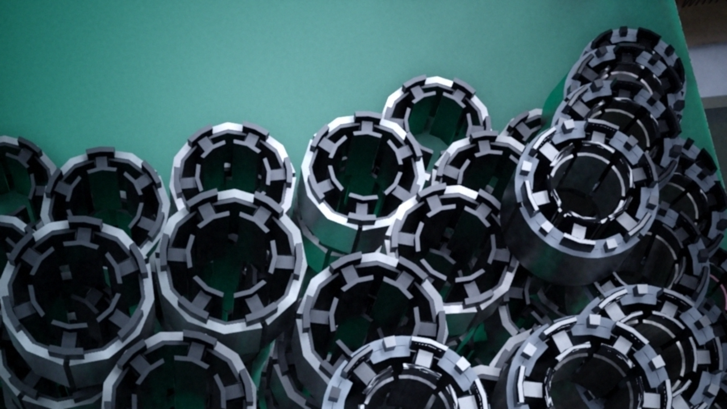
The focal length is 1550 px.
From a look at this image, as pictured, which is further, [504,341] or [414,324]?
[504,341]

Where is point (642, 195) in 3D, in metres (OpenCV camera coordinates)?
(0.072, -0.002, 0.398)

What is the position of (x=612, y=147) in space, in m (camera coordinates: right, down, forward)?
(0.065, -0.015, 0.406)

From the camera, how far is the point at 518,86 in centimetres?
54.6

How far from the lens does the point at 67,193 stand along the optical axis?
450mm

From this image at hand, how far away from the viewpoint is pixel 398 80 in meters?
0.542

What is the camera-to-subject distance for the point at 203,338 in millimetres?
369

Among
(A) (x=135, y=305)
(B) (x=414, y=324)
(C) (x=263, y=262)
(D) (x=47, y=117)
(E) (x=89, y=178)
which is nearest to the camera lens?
(B) (x=414, y=324)

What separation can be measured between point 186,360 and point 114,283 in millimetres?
34

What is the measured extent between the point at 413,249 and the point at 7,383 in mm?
113

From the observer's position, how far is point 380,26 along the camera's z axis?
0.549 meters

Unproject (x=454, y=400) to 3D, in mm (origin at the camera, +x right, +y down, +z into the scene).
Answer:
(20, 42, 335)

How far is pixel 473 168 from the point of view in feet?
1.554

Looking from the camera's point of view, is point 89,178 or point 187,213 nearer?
point 187,213

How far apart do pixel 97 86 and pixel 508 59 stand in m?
0.144

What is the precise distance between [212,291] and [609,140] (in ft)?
0.365

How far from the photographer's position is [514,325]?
45.2 centimetres

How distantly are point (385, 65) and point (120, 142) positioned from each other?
9.6 centimetres

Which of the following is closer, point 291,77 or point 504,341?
point 504,341

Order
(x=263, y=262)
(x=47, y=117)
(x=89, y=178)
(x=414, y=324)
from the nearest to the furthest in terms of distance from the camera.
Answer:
(x=414, y=324) → (x=263, y=262) → (x=89, y=178) → (x=47, y=117)

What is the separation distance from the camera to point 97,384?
15.57 inches

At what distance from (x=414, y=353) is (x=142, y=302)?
72 millimetres

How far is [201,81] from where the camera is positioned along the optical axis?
53.5cm
